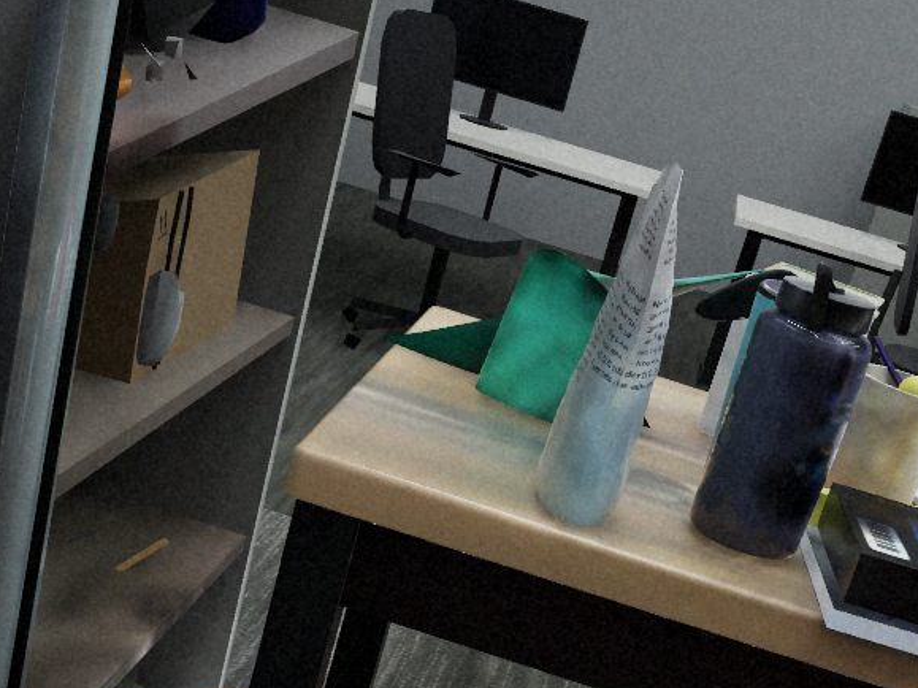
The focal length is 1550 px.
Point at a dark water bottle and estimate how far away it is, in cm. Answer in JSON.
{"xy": [817, 378], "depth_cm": 113.1}
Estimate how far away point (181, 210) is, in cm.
186.6
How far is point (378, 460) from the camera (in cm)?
114.7
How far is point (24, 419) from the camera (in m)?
1.189
